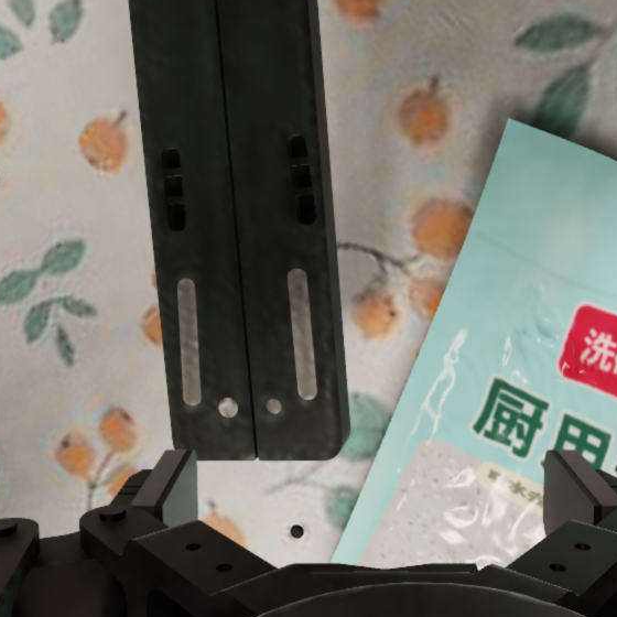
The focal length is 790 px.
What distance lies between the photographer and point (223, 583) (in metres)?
0.12

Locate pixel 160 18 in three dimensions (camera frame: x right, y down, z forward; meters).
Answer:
(-0.048, -0.095, 0.258)

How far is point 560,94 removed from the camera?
1.052 ft

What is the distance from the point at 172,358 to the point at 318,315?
0.179 feet

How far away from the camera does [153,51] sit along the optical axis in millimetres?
260

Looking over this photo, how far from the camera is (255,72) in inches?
9.93

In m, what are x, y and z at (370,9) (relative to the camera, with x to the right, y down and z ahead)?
(0.027, -0.128, 0.334)

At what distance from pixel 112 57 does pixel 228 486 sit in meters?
0.21

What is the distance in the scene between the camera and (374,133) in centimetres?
34.1

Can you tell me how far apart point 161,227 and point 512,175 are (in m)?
0.15

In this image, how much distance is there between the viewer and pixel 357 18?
33.5 cm

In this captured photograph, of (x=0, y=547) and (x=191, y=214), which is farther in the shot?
(x=191, y=214)

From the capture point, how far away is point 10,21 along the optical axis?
1.222ft

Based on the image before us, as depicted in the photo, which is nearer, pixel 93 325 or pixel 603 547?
pixel 603 547

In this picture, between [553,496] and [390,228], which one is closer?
[553,496]

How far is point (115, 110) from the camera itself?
1.203 ft

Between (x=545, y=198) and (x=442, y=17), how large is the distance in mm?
88
